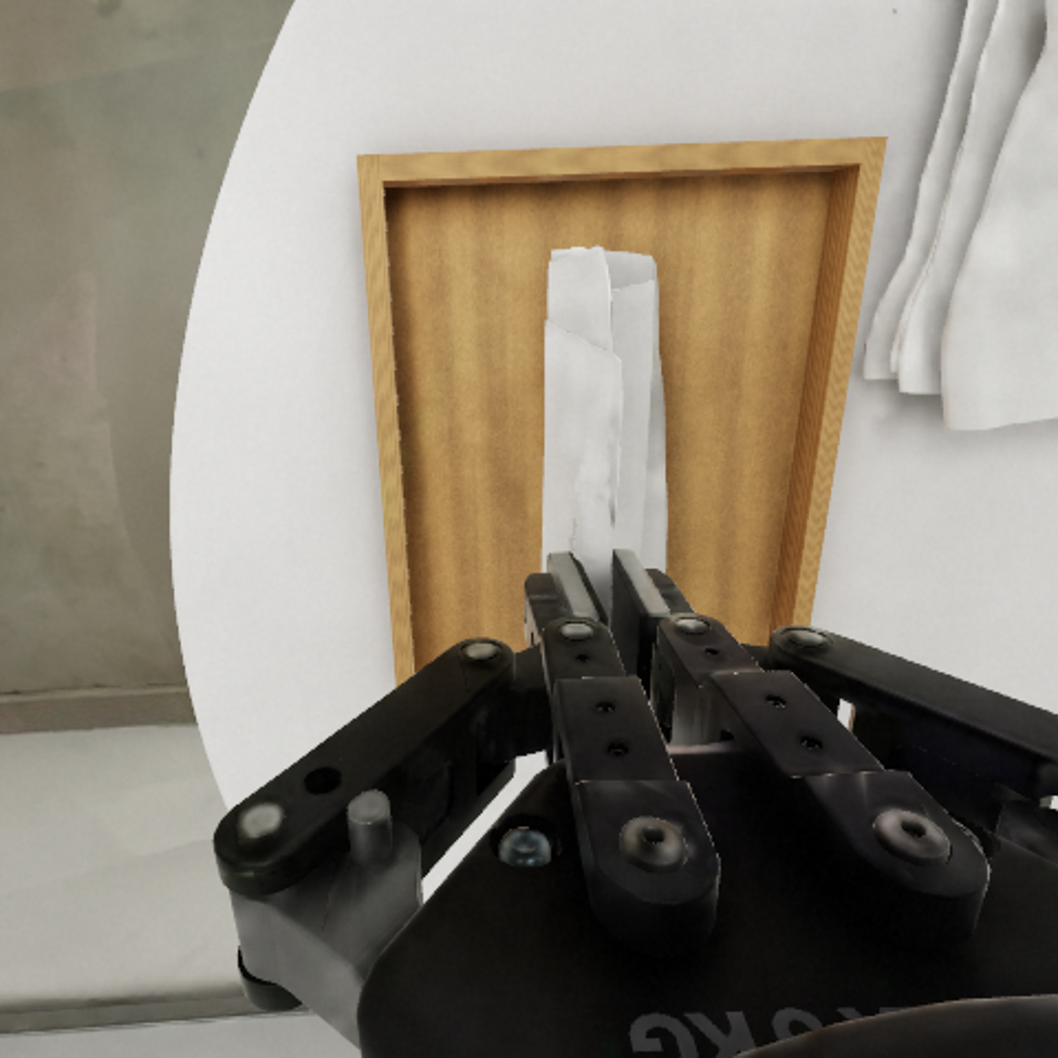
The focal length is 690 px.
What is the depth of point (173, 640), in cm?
113.4
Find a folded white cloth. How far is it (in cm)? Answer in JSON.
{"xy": [602, 322], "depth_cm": 16.2}
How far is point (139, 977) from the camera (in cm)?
67.7
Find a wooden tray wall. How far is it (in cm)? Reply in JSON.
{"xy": [677, 153], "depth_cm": 23.1}
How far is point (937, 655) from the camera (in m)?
0.334
